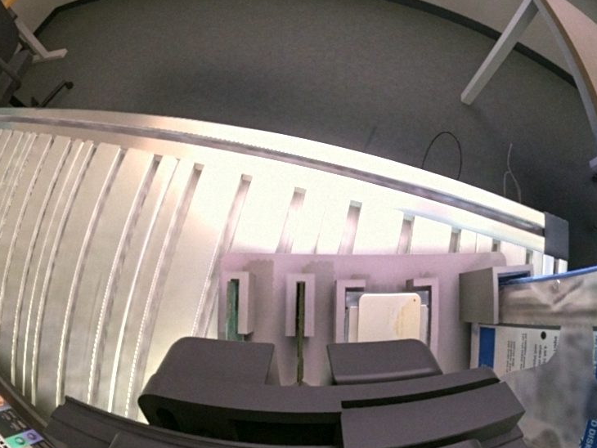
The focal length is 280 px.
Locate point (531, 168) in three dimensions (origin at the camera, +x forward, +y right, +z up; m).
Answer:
(1.103, 1.207, 0.281)

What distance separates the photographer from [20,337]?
168 millimetres

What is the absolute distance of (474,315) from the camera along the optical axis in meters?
0.148

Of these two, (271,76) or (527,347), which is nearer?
(527,347)

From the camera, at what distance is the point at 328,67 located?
4.062ft

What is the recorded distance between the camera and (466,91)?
3.731ft

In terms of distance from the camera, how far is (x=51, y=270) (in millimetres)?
194

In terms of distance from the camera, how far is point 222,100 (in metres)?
1.196

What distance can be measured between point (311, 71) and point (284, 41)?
283mm

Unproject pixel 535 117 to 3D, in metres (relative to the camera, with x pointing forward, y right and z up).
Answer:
(1.187, 1.412, 0.629)

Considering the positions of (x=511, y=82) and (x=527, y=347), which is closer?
(x=527, y=347)

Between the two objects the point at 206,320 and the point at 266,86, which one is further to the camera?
the point at 266,86

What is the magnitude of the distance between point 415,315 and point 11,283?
0.368 m

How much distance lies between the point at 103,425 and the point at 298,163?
0.673ft

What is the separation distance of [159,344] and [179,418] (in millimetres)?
169

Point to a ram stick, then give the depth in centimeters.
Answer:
[301,358], 12.8 centimeters

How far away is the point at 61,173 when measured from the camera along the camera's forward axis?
207 millimetres

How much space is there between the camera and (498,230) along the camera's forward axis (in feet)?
0.619
